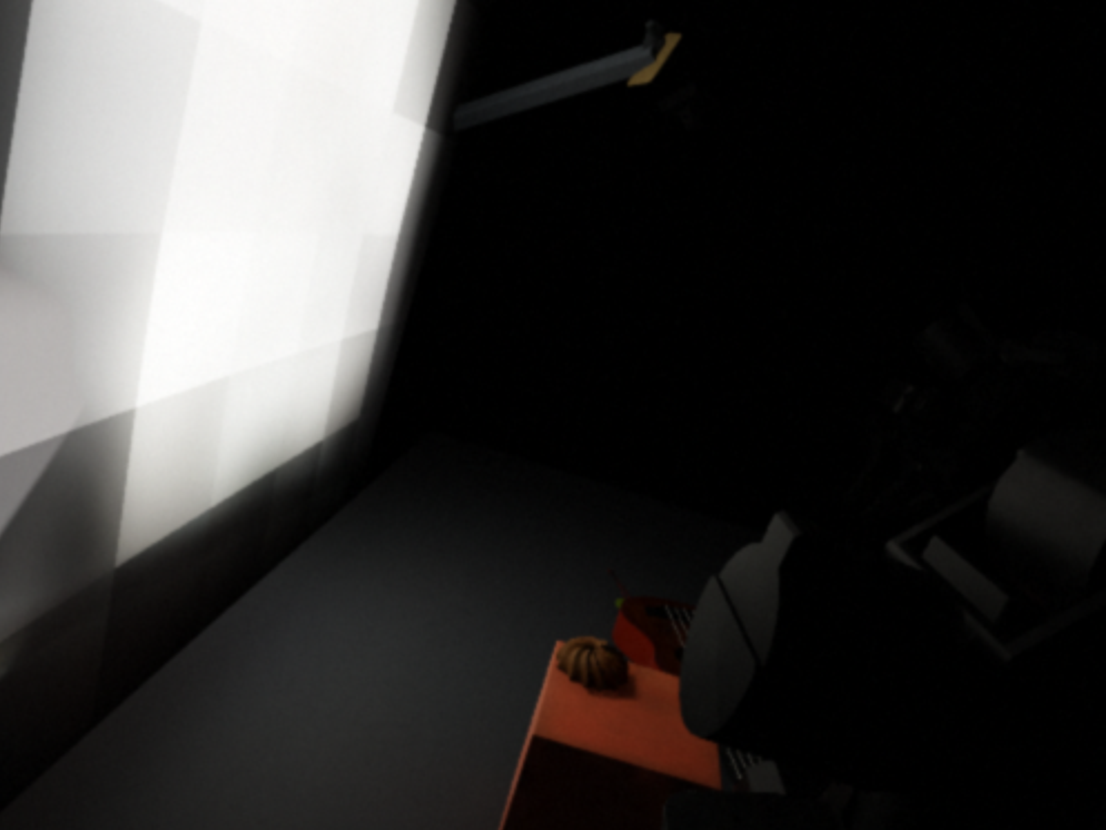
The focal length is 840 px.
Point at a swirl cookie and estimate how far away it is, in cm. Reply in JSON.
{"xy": [581, 664], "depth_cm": 48.0}
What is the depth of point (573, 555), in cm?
91.8
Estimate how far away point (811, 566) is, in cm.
22.9
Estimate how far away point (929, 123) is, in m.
1.271
